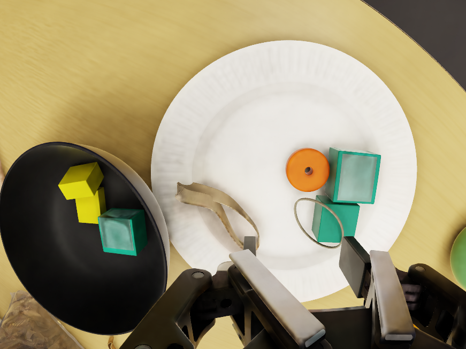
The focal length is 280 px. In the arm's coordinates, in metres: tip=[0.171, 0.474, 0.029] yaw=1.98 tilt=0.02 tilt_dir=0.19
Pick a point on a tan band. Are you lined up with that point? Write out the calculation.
Tan band: at (207, 195)
Where the gripper would land: (284, 210)
Offset right in the picture ≈ -0.065 m
Offset up in the picture ≈ 0.017 m
Picture right, in the arm's axes = (cos(yaw), sin(yaw)) = (cos(1.98), sin(1.98)) = (-0.398, 0.917)
Picture up, in the arm's axes = (-sin(yaw), cos(yaw)) = (-0.917, -0.398)
Move = offset right · picture right + offset up · picture up = -0.065 · (-0.398, 0.917) + 0.017 · (-0.917, -0.398) = (0.010, -0.066) m
New position = tip + move = (0.171, 0.474) + (0.010, -0.066) = (0.181, 0.408) m
Distance to move = √(0.010² + (-0.066)²) = 0.067 m
Lined up (within 0.02 m)? 0.067 ≥ 0.02, so no
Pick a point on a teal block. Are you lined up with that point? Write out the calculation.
Teal block: at (116, 230)
Where the gripper would land: (284, 210)
Offset right in the picture ≈ -0.141 m
Offset up in the picture ≈ -0.008 m
Picture right, in the arm's axes = (cos(yaw), sin(yaw)) = (cos(1.98), sin(1.98)) = (-0.398, 0.917)
Picture up, in the arm's axes = (-sin(yaw), cos(yaw)) = (-0.917, -0.398)
Move = offset right · picture right + offset up · picture up = -0.141 · (-0.398, 0.917) + (-0.008) · (-0.917, -0.398) = (0.063, -0.126) m
New position = tip + move = (0.171, 0.474) + (0.063, -0.126) = (0.234, 0.348) m
Distance to move = √(0.063² + (-0.126)²) = 0.141 m
Lined up (within 0.02 m)? 0.141 ≥ 0.02, so no
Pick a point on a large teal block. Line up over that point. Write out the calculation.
Large teal block: at (342, 181)
Where the gripper would land: (284, 210)
Offset right in the picture ≈ 0.041 m
Offset up in the picture ≈ 0.034 m
Picture right, in the arm's axes = (cos(yaw), sin(yaw)) = (cos(1.98), sin(1.98)) = (-0.398, 0.917)
Picture up, in the arm's axes = (-sin(yaw), cos(yaw)) = (-0.917, -0.398)
Move = offset right · picture right + offset up · picture up = 0.041 · (-0.398, 0.917) + 0.034 · (-0.917, -0.398) = (-0.047, 0.024) m
New position = tip + move = (0.171, 0.474) + (-0.047, 0.024) = (0.124, 0.498) m
Distance to move = √((-0.047)² + 0.024²) = 0.053 m
Lined up to begin with (within 0.02 m)? 0.053 ≥ 0.02, so no
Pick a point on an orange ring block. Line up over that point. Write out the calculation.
Orange ring block: at (298, 164)
Where the gripper would land: (284, 210)
Offset right in the picture ≈ 0.008 m
Offset up in the picture ≈ 0.042 m
Picture right, in the arm's axes = (cos(yaw), sin(yaw)) = (cos(1.98), sin(1.98)) = (-0.398, 0.917)
Picture up, in the arm's axes = (-sin(yaw), cos(yaw)) = (-0.917, -0.398)
Move = offset right · picture right + offset up · picture up = 0.008 · (-0.398, 0.917) + 0.042 · (-0.917, -0.398) = (-0.042, -0.009) m
New position = tip + move = (0.171, 0.474) + (-0.042, -0.009) = (0.129, 0.465) m
Distance to move = √((-0.042)² + (-0.009)²) = 0.043 m
Lined up to begin with (within 0.02 m)? 0.043 ≥ 0.02, so no
